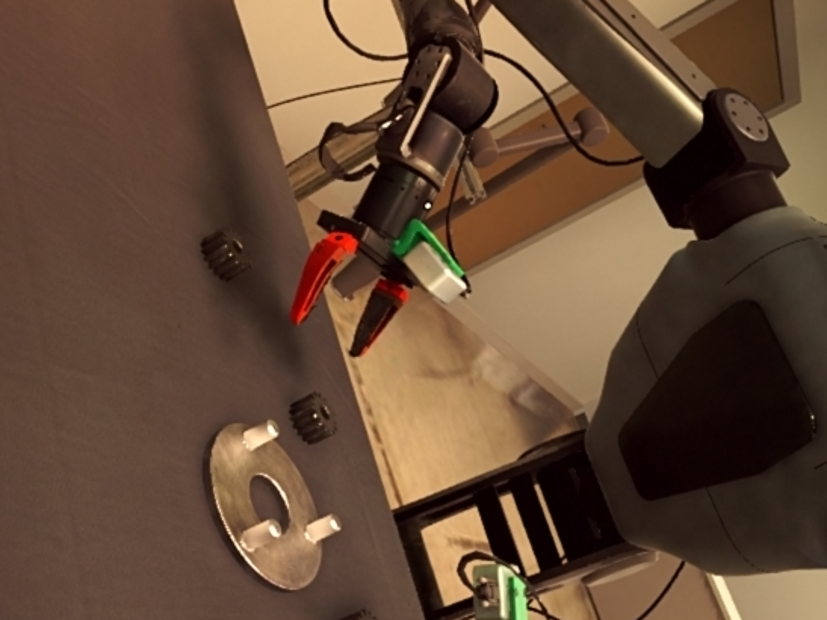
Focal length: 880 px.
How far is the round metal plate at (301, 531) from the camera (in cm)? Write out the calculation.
Actual size ≈ 13.8 cm
Edges: (216, 432), (313, 579)
Size in the image = √((313 − 216)² + (579 − 432)²) = 176 px
Depth = focal length × actual size / size in the image = 880 × 13.8 / 176 = 69.0 cm
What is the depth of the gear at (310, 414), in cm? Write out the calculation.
Actual size ≈ 4.2 cm
Edges: (302, 397), (323, 439)
Size in the image = √((323 − 302)² + (439 − 397)²) = 47 px
Depth = focal length × actual size / size in the image = 880 × 4.2 / 47 = 78.6 cm
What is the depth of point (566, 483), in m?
1.137
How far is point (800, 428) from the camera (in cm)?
78.0
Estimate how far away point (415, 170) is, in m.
0.730
